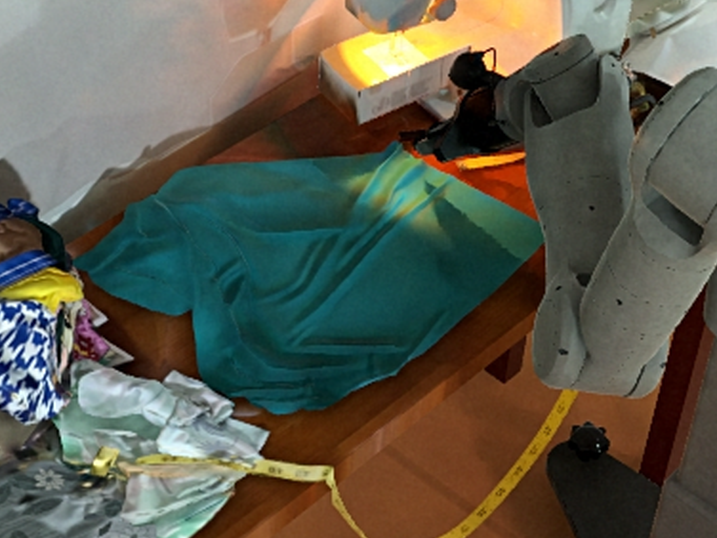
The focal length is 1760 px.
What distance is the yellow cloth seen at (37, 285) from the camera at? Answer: Depth: 5.7 feet.
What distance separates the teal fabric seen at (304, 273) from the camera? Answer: The depth is 6.4 feet.
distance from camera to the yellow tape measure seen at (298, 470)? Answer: Its depth is about 5.8 feet.
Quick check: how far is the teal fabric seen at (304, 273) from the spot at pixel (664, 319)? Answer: ~1.7 feet
